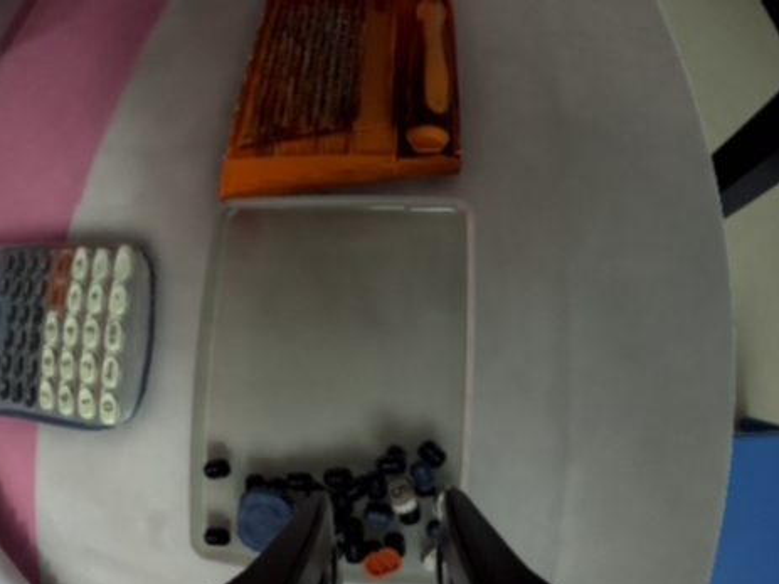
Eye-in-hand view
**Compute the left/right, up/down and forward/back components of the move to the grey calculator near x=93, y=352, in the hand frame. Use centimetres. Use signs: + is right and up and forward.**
[-10.8, +1.1, +5.5]

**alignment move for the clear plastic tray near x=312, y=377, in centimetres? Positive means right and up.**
[-2.3, +0.6]

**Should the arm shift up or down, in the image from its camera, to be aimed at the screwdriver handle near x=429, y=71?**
up

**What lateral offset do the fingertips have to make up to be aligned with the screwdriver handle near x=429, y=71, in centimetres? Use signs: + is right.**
+1.6

